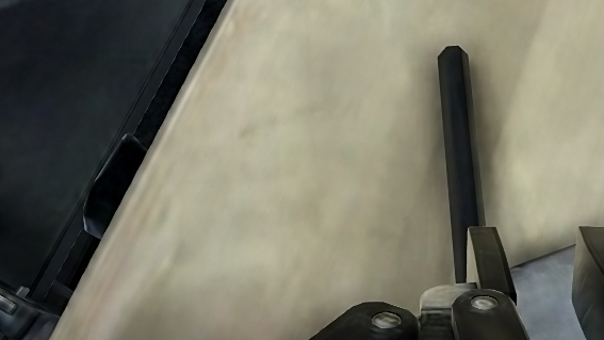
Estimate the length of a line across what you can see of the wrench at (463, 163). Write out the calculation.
Real span ≈ 1.1 cm
Edges: (446, 165), (479, 162)
Span in the image = √((479 - 446)² + (165 - 162)²) = 33 px
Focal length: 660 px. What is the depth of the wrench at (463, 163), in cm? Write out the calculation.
Distance from the camera = focal length · real span / span in the image = 660 · 1.1 / 33 = 22.0 cm
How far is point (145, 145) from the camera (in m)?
1.099
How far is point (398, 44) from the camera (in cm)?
24.1
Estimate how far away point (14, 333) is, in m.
0.264
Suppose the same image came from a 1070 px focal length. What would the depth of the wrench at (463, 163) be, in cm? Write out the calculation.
Distance from the camera = focal length · real span / span in the image = 1070 · 1.1 / 33 = 35.7 cm
